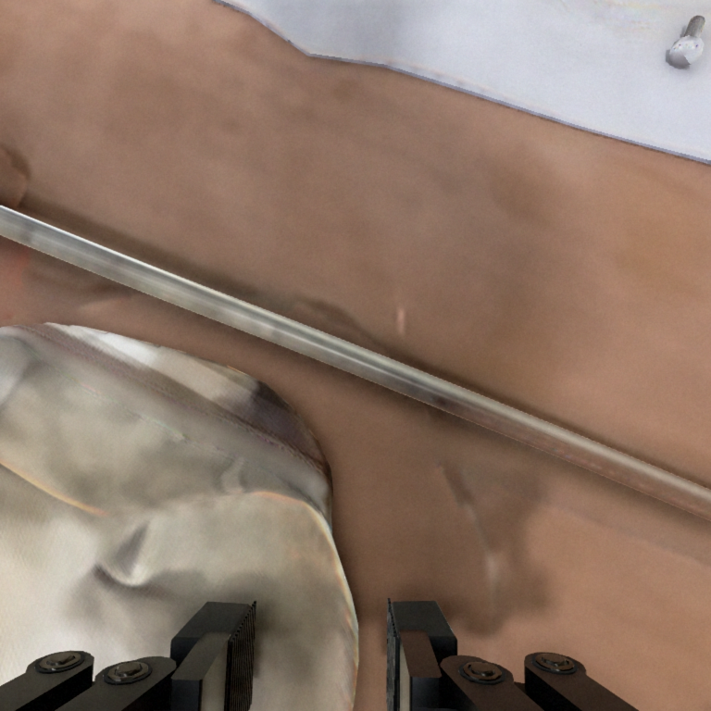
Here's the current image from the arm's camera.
(1) Left or right: where is point (588,527) relative to the jaws? Tell me briefly.
Solution: Right, as far as I can tell.
(2) My hand camera: how far up or down to point (279,272) from my aim? Answer in inches. Tell me briefly.
Solution: 2.8 inches up.
(3) Are my finger tips less than 2.1 inches off from point (165,68)?
Solution: no
(4) In image terms, is point (279,272) left of the end effector?
Solution: yes
(5) How far ahead of your fingertips is point (279,272), counting only the way the gripper faces? Answer in inches. Answer in a sentence.
Solution: I'd say 0.4 inches.
